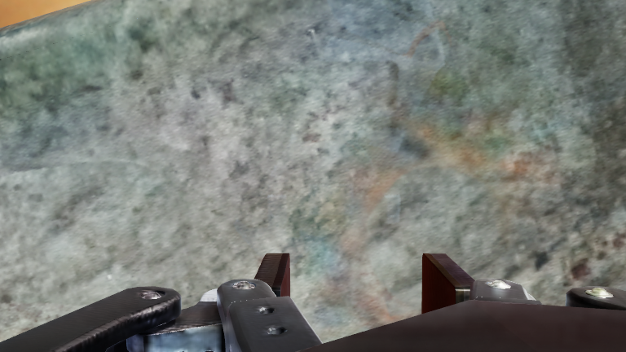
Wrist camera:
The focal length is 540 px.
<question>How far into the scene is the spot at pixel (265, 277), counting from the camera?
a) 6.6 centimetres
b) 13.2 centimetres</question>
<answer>b</answer>
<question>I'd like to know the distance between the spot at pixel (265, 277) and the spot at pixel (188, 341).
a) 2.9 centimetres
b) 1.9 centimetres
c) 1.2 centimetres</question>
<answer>a</answer>
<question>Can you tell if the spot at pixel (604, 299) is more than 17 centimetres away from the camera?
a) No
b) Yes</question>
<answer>a</answer>
